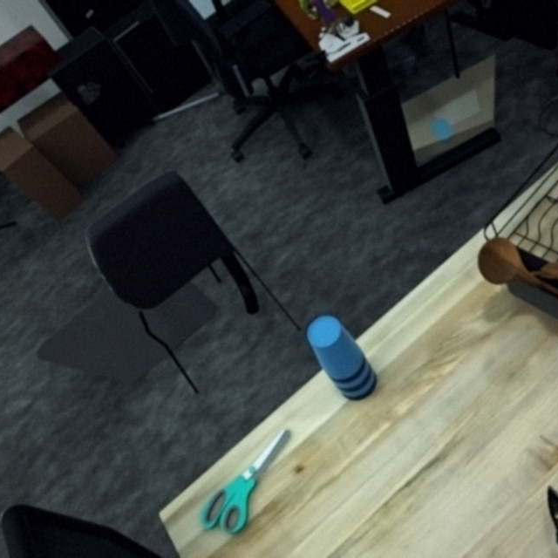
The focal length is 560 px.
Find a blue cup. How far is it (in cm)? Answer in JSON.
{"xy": [325, 340], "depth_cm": 86.7}
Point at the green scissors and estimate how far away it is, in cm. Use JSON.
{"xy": [238, 494], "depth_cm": 97.5}
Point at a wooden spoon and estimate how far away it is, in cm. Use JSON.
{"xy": [509, 267], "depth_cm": 87.5}
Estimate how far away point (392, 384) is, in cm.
101.0
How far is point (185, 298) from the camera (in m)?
2.455
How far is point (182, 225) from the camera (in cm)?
157.7
